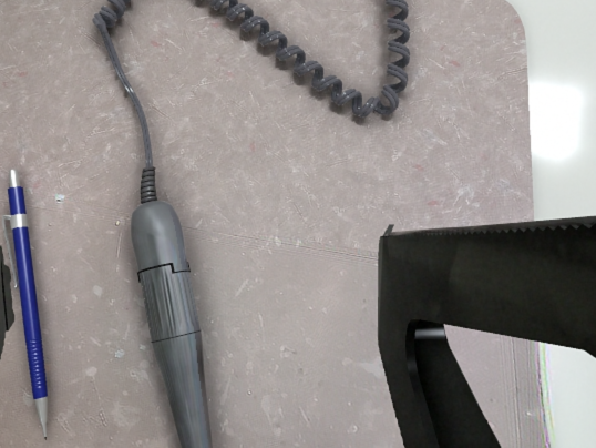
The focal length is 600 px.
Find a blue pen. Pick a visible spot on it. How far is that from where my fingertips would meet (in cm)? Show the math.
Where the fingertips would meet: pixel (194, 279), depth: about 8.9 cm
Blue pen: pixel (19, 203), depth: about 36.3 cm
Ahead = object depth - fingertip depth = 36.3 - 8.9 = 27.4 cm
Right of the fingertips: about -14.1 cm
Down from the fingertips: about -0.1 cm
Straight-line distance = sqrt(ahead^2 + right^2 + down^2) = sqrt(27.4^2 + (-14.1)^2 + (-0.1)^2) = 30.8 cm
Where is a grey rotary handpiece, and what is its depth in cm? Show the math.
Location: (176, 309)
Edge pixels: (149, 330), (199, 321)
Span in pixels = sqrt((199 - 149)^2 + (330 - 321)^2) = 51 px
Actual span: about 2.8 cm
Distance = focal length * actual span / span in pixels = 600 * 2.8 / 51 = 32.9 cm
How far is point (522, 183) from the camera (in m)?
0.375
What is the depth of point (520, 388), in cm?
34.9
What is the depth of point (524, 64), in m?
0.392
